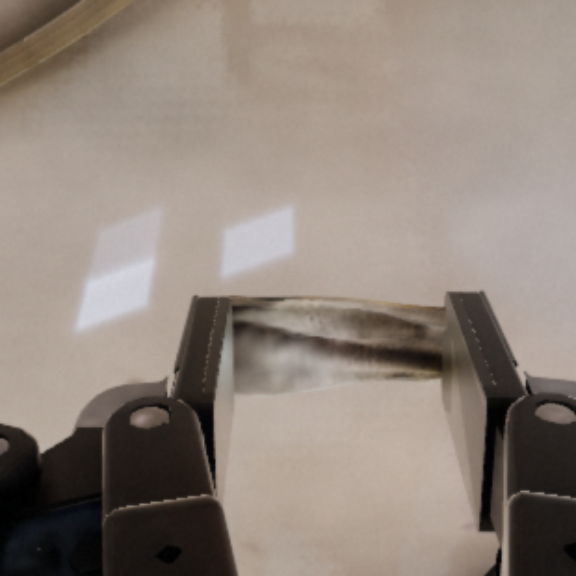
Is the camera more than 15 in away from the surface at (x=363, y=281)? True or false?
False.
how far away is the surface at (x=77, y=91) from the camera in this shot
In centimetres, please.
About 17.6 cm.
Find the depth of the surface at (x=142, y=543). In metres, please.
About 0.085 m.
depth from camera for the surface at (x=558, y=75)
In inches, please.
About 6.8 in.
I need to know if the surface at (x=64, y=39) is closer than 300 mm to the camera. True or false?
True.
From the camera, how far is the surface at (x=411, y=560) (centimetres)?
About 31.0 cm.
